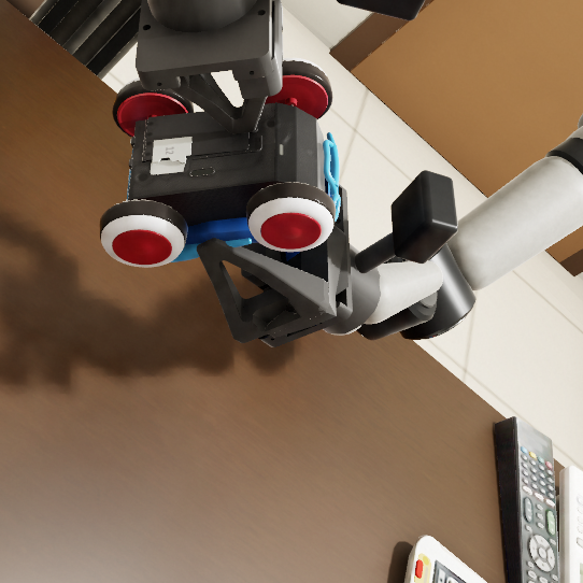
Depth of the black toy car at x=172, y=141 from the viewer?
65.1 centimetres
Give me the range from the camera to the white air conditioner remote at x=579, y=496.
107.0 centimetres
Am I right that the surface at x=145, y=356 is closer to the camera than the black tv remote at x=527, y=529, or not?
yes
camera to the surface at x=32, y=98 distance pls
88.6 centimetres
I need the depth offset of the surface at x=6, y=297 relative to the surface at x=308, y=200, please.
17.4 centimetres
